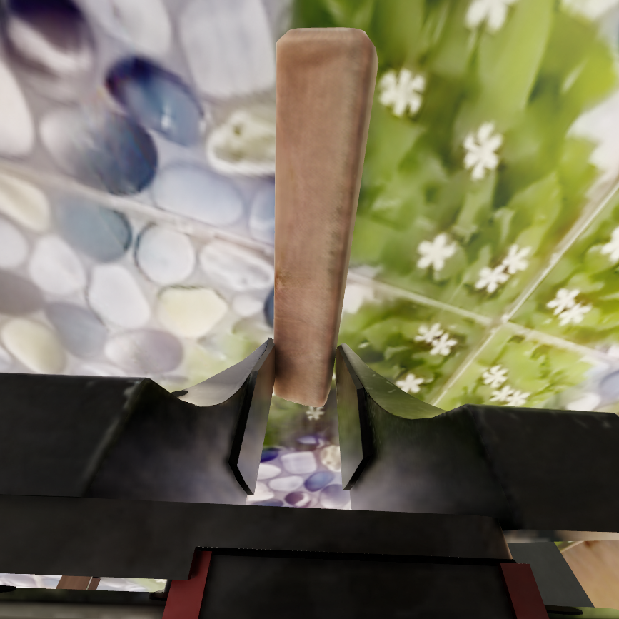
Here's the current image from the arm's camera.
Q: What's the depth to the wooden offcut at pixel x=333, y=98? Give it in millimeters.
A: 80mm
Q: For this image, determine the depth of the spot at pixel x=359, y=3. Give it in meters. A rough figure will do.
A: 0.12m
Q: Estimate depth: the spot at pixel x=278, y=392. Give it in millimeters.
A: 146mm
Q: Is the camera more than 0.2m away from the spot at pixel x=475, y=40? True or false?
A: false
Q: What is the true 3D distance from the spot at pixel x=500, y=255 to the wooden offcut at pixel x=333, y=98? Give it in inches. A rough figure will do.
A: 6in
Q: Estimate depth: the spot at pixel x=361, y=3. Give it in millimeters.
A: 117mm
